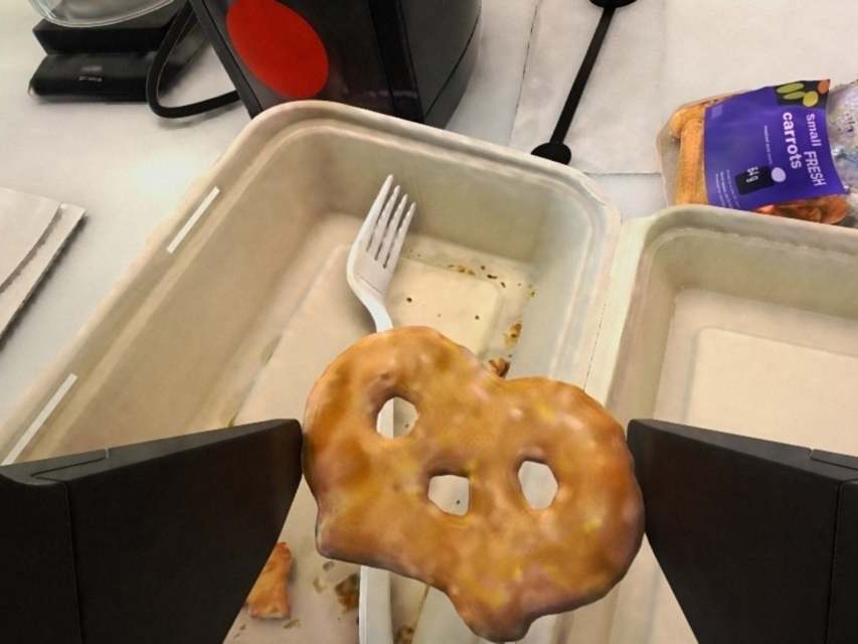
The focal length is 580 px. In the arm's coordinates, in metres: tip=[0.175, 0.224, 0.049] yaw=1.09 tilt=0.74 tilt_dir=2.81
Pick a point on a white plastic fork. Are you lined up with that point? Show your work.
White plastic fork: at (365, 274)
Where the gripper would land if it went straight down: (504, 555)
Error right in the picture ~ -0.054 m
Error up in the picture ~ 0.113 m
Picture right, in the arm's axes = (cos(yaw), sin(yaw)) = (cos(1.09), sin(1.09)) = (0.462, 0.887)
Picture up, in the arm's axes = (-sin(yaw), cos(yaw)) = (-0.887, 0.462)
Move = error right * picture right + error up * picture up = -0.054 * (0.462, 0.887) + 0.113 * (-0.887, 0.462) = (-0.125, 0.004) m
Goal = tip + move = (0.175, 0.224) + (-0.125, 0.004) = (0.050, 0.228) m
Distance to move = sqrt((-0.125)**2 + 0.004**2) = 0.125 m
Lined up (within 0.02 m)? 0.125 >= 0.02, so no
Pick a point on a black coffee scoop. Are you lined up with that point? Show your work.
Black coffee scoop: at (563, 151)
Where the gripper would land if it went straight down: (504, 555)
Error right in the picture ~ 0.034 m
Error up in the picture ~ 0.207 m
Picture right, in the arm's axes = (cos(yaw), sin(yaw)) = (cos(1.09), sin(1.09)) = (0.462, 0.887)
Picture up, in the arm's axes = (-sin(yaw), cos(yaw)) = (-0.887, 0.462)
Move = error right * picture right + error up * picture up = 0.034 * (0.462, 0.887) + 0.207 * (-0.887, 0.462) = (-0.168, 0.126) m
Goal = tip + move = (0.175, 0.224) + (-0.168, 0.126) = (0.007, 0.350) m
Distance to move = sqrt((-0.168)**2 + 0.126**2) = 0.210 m
Lined up (within 0.02 m)? 0.210 >= 0.02, so no
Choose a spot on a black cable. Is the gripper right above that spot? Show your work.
Black cable: at (185, 8)
Where the gripper would land if it went straight down: (504, 555)
Error right in the picture ~ -0.200 m
Error up in the picture ~ 0.346 m
Picture right, in the arm's axes = (cos(yaw), sin(yaw)) = (cos(1.09), sin(1.09)) = (0.462, 0.887)
Picture up, in the arm's axes = (-sin(yaw), cos(yaw)) = (-0.887, 0.462)
Move = error right * picture right + error up * picture up = -0.200 * (0.462, 0.887) + 0.346 * (-0.887, 0.462) = (-0.399, -0.018) m
Goal = tip + move = (0.175, 0.224) + (-0.399, -0.018) = (-0.224, 0.206) m
Distance to move = sqrt((-0.399)**2 + (-0.018)**2) = 0.399 m
Lined up (within 0.02 m)? 0.399 >= 0.02, so no
